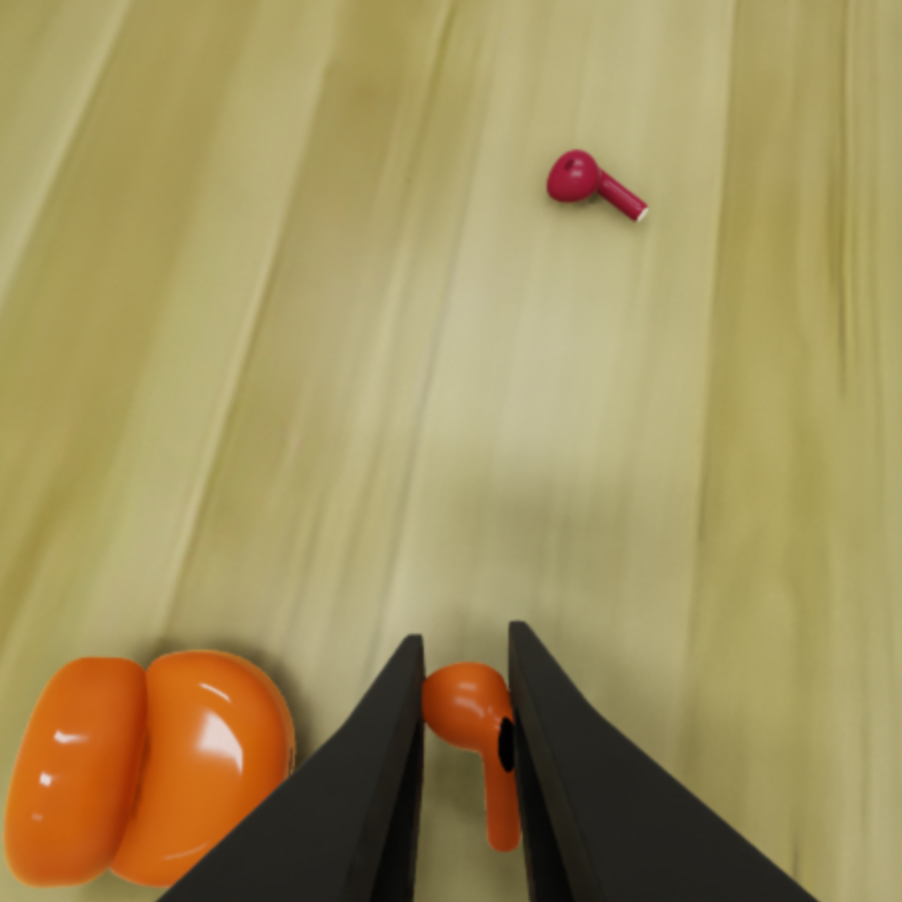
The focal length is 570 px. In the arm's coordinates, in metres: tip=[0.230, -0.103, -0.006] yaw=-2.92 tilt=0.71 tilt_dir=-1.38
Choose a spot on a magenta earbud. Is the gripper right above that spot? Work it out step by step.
Magenta earbud: at (578, 166)
Going straight down, the gripper lands at: (462, 642)
Gap right in the picture ~ 0.039 m
Gap up in the picture ~ 0.143 m
Picture right, in the arm's axes = (cos(yaw), sin(yaw)) = (cos(-2.92), sin(-2.92)) = (-0.976, -0.220)
Picture up, in the arm's axes = (-sin(yaw), cos(yaw)) = (0.220, -0.976)
Move = gap right * picture right + gap up * picture up = 0.039 * (-0.976, -0.220) + 0.143 * (0.220, -0.976) = (-0.007, -0.148) m
Target = tip + move = (0.230, -0.103) + (-0.007, -0.148) = (0.223, -0.251) m
Distance to move = sqrt((-0.007)**2 + (-0.148)**2) = 0.148 m
Lined up (within 0.02 m)? 0.148 >= 0.02, so no
